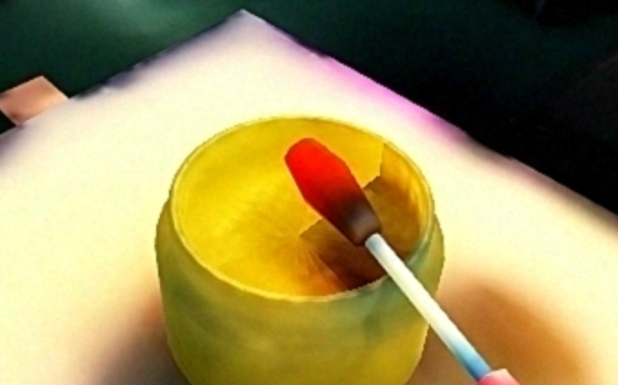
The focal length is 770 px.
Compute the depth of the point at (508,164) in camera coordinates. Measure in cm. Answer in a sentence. It's roughly 22.2 cm from the lens.
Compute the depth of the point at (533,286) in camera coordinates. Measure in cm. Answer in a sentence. It's roughly 19.1 cm from the lens.
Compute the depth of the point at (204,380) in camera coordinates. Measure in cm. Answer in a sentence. It's roughly 15.6 cm from the lens.
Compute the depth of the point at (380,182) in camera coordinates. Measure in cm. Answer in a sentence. It's roughly 17.1 cm from the lens.
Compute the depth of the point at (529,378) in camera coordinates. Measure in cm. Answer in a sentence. It's roughly 17.2 cm from the lens.
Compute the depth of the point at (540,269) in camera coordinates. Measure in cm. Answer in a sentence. It's roughly 19.4 cm from the lens.
